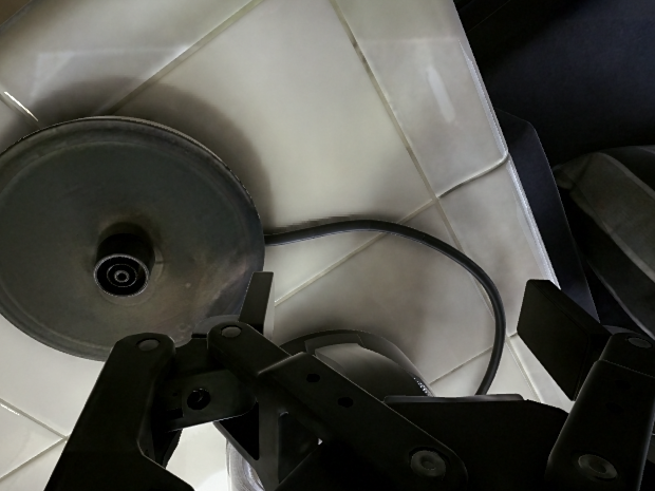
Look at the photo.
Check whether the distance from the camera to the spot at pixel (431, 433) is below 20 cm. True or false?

true

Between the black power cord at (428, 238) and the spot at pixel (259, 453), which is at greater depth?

That would be the black power cord at (428, 238).

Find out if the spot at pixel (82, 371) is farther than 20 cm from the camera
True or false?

true

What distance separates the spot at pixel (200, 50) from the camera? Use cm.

It's roughly 22.4 cm from the lens.

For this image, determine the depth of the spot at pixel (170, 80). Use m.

0.227 m, roughly.

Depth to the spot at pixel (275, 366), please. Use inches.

That's 3.7 in.

